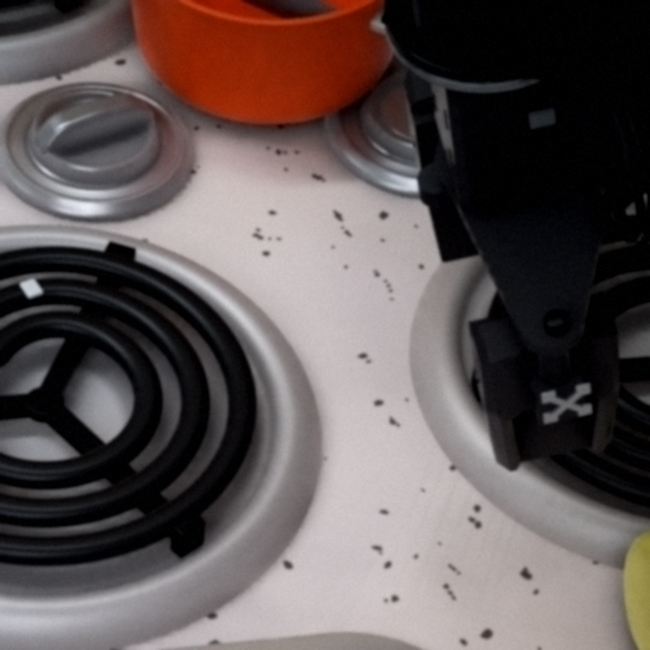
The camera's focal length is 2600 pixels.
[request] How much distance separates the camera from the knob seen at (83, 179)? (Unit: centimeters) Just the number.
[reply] 71.0
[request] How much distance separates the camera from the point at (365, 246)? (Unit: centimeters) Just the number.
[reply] 71.2
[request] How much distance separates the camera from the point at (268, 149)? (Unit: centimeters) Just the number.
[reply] 73.6
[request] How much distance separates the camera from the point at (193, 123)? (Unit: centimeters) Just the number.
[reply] 74.0
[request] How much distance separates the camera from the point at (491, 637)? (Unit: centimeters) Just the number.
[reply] 62.2
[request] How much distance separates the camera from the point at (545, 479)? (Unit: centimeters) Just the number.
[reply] 64.6
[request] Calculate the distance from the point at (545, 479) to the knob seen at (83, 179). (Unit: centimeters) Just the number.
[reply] 15.7
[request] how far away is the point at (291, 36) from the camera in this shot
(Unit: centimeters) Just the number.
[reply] 70.4
